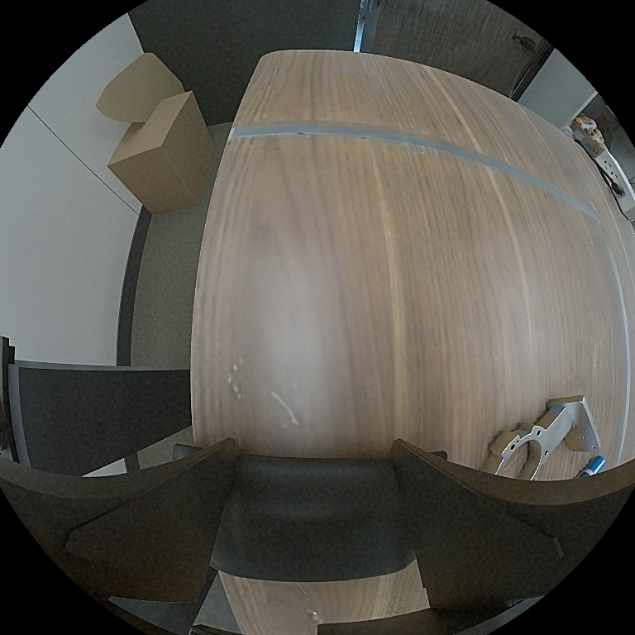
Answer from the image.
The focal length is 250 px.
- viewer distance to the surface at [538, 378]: 12 cm
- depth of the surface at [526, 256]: 14 cm
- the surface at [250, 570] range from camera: 8 cm
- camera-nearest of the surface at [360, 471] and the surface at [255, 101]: The surface at [360, 471]
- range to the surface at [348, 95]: 16 cm
